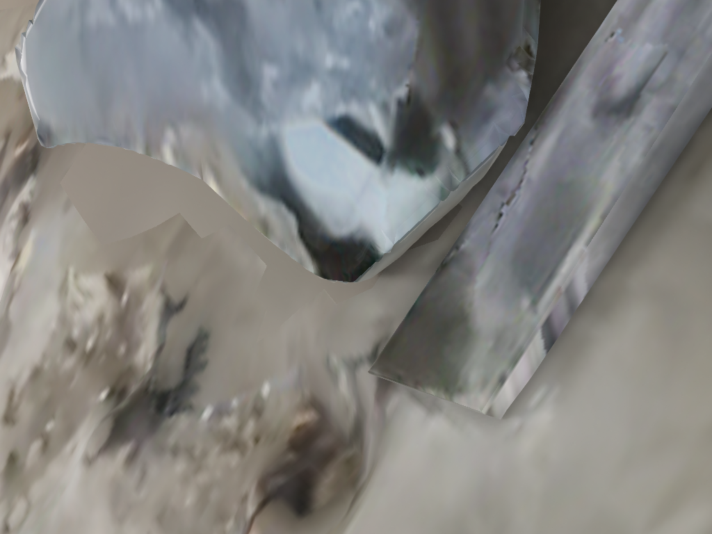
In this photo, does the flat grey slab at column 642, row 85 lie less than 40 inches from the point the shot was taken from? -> Yes
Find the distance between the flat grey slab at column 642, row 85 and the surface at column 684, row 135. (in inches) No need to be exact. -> 1 inch
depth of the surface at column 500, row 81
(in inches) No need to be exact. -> 23 inches
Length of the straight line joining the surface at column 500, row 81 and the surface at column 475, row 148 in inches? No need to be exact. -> 1 inch
